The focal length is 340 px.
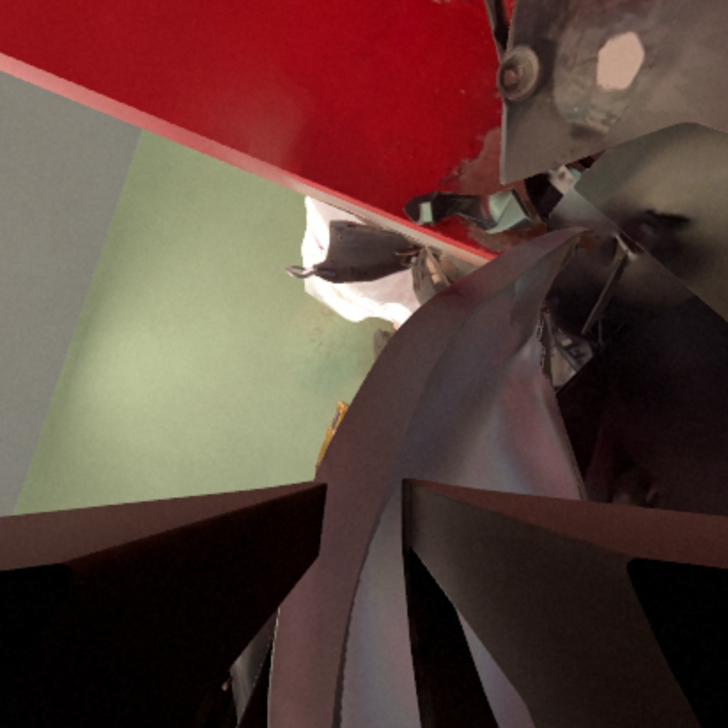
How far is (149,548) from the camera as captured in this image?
1.7 cm

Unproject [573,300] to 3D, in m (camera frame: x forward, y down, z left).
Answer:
(0.514, -0.120, -0.336)

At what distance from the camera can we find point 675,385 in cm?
46.3

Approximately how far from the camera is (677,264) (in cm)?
36.5

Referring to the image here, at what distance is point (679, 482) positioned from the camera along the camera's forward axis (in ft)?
1.568

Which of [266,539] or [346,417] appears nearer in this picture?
[266,539]

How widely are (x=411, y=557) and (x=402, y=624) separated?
47mm

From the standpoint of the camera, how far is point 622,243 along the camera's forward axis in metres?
0.435

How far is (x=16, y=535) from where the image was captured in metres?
0.018

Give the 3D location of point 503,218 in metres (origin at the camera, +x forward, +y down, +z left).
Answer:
(0.534, -0.268, -0.245)

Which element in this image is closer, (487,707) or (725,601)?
(725,601)

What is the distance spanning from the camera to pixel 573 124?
0.270 metres

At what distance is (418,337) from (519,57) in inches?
14.44

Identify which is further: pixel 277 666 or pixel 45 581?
pixel 277 666

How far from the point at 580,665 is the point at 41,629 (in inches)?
1.39

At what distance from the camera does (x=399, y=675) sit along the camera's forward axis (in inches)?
3.70

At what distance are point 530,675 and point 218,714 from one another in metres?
0.449

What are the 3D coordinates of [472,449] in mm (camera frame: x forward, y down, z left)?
(158, 31, -49)

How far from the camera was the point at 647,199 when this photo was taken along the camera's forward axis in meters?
0.354

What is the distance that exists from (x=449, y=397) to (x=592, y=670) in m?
0.127
